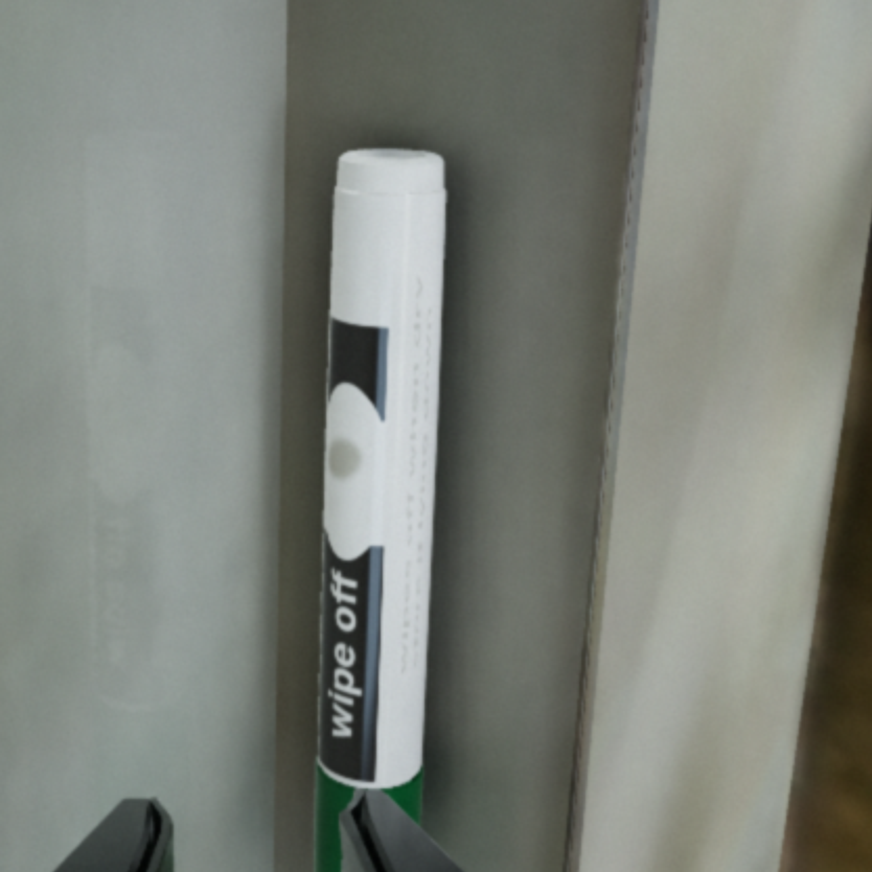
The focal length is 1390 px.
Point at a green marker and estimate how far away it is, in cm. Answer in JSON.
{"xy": [362, 488], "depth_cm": 20.9}
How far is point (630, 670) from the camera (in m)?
0.55
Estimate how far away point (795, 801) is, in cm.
104.9
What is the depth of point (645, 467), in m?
0.52
